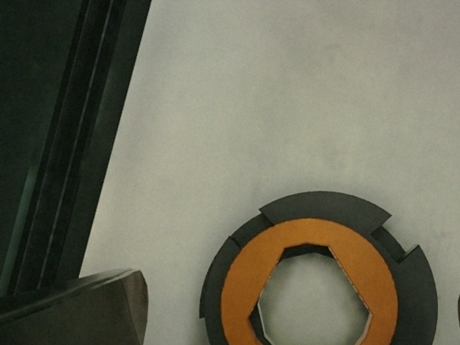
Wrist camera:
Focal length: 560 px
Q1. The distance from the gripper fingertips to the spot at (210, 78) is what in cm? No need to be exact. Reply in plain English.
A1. I'd put it at 8 cm.

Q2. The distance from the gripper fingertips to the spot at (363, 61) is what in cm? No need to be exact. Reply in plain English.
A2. I'd put it at 8 cm.

